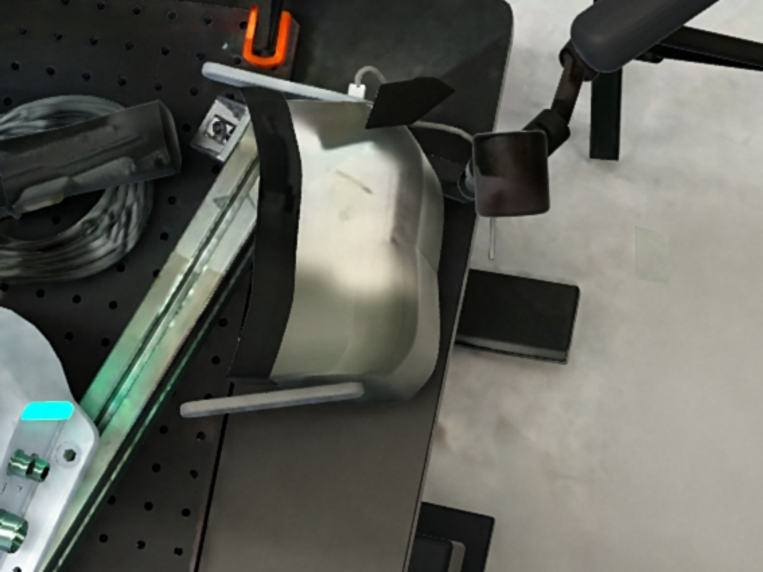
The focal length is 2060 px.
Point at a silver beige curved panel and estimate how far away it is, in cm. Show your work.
Position in the image: (338, 287)
Edges: (308, 404), (328, 90)
Span in pixels = √((328 − 308)² + (404 − 90)²) = 315 px
Real span ≈ 19.2 cm
Depth = focal length × real span ÷ span in pixels = 2060 × 19.2 ÷ 315 = 125.6 cm
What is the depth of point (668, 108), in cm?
214.9
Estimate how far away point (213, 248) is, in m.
1.333
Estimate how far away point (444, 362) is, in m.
1.339
